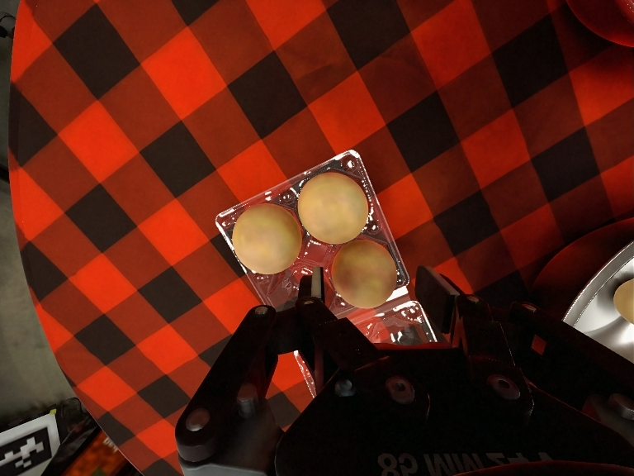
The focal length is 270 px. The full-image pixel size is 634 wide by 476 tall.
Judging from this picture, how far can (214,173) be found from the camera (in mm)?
202

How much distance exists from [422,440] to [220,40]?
8.97 inches

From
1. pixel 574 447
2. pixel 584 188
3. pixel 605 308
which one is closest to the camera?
pixel 574 447

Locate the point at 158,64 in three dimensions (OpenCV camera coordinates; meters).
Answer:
(-0.107, -0.117, 0.181)

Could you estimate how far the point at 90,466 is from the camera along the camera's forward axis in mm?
1085

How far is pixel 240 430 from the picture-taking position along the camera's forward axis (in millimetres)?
71

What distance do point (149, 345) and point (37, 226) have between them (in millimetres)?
131

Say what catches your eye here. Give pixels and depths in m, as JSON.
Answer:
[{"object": "egg", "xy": [370, 268], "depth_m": 0.159}]

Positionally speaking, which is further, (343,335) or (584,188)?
(584,188)

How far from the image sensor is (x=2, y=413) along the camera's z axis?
1.242 m

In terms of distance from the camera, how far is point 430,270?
0.494 feet

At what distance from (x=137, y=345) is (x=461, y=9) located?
14.37 inches

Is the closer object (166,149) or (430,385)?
(430,385)

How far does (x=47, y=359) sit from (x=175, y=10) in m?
1.595

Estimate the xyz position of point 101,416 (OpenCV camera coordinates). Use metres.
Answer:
(-0.219, 0.181, 0.274)

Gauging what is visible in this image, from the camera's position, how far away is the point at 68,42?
176 mm

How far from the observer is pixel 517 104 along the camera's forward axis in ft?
0.620

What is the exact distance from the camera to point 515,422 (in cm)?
6.2
